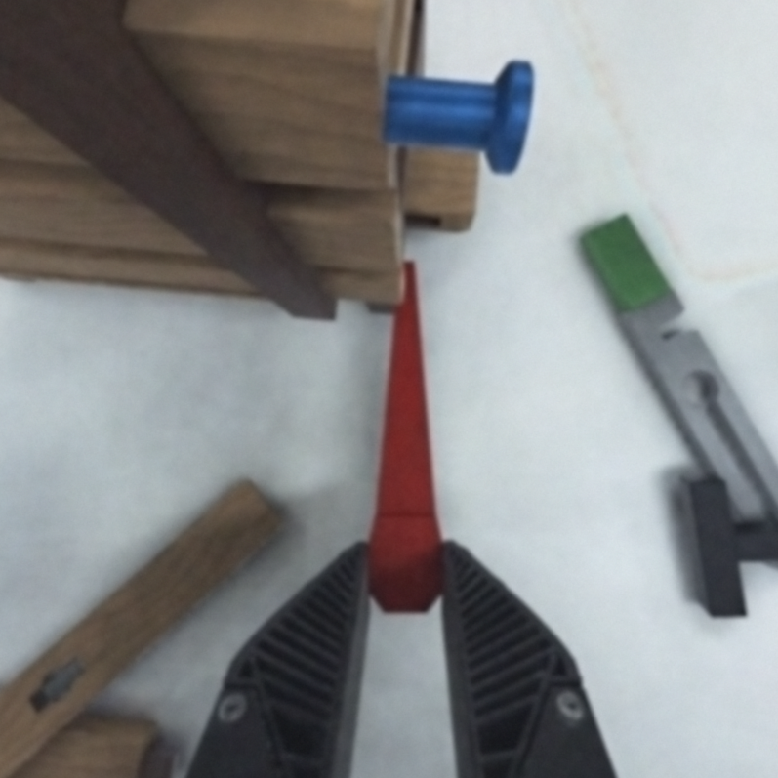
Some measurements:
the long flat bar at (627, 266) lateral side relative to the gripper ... right
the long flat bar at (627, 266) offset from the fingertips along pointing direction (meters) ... 0.062
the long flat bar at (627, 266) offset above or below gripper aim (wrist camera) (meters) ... 0.084 up
